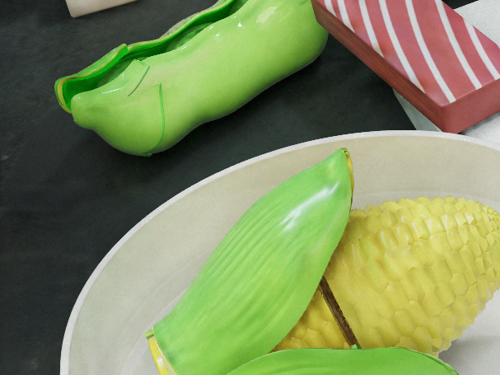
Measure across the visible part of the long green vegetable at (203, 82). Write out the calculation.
Physical size ≈ 2.4 cm
Opposite edges: (182, 44), (223, 116)
Size in pixels = √((223 - 182)² + (116 - 44)²) = 83 px
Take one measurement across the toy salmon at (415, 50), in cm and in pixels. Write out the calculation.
Physical size ≈ 2.7 cm
Opposite edges: (388, 83), (452, 9)
Size in pixels = √((452 - 388)² + (83 - 9)²) = 98 px
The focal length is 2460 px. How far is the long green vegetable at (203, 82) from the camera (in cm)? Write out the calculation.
Distance from the camera = focal length × physical size / size in pixels = 2460 × 2.4 / 83 = 71.1 cm
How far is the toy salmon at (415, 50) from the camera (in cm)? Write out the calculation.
Distance from the camera = focal length × physical size / size in pixels = 2460 × 2.7 / 98 = 67.8 cm
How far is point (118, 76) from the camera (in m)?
0.67
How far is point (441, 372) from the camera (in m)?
0.51
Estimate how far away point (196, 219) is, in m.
0.56
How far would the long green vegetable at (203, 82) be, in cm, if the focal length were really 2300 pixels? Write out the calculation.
Distance from the camera = focal length × physical size / size in pixels = 2300 × 2.4 / 83 = 66.5 cm
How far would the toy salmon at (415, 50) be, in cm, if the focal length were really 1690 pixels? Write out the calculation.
Distance from the camera = focal length × physical size / size in pixels = 1690 × 2.7 / 98 = 46.6 cm
